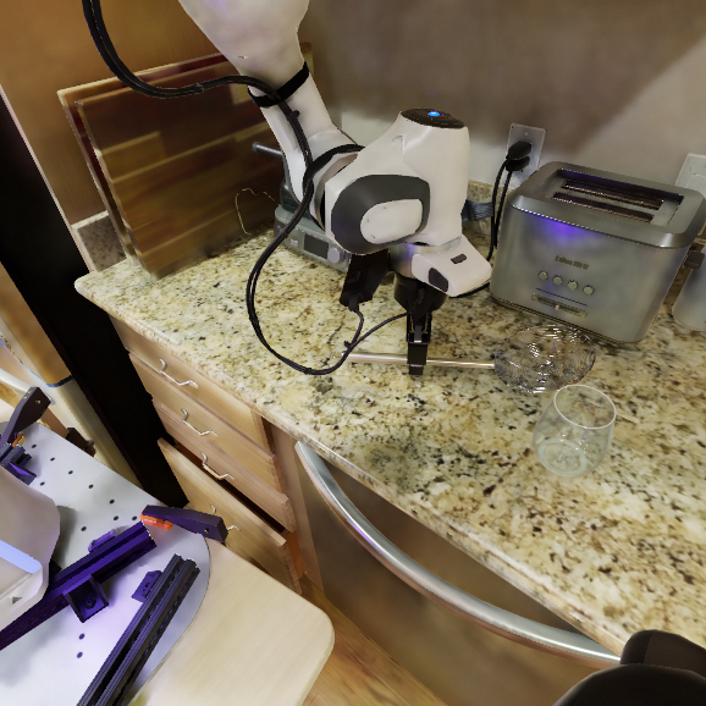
Is the drinking glass seen at (569, 446) nearer to the point the photo was taken from than the metal utensil seen at (453, 363)? Reply YES or NO.
Answer:
YES
how far away is the metal utensil seen at (453, 363) from the drinking glass seen at (569, 446)
(in mm)
Answer:
They're about 228mm apart.
From the camera, how far is pixel (367, 625), in mm?
Answer:
The camera is 1125mm from pixel (367, 625).
is the camera less than 840mm away from pixel (67, 611)
Reply YES or NO.
Answer:
YES
between pixel (503, 616) and pixel (385, 309) which is further from camera
Answer:
Farther: pixel (385, 309)
Which is at less depth: pixel (704, 69) or pixel (385, 678)?
Answer:
Looks like pixel (704, 69).
Can you estimate how far pixel (67, 611) is from pixel (367, 625), in mm?
Answer:
Close to 829mm.
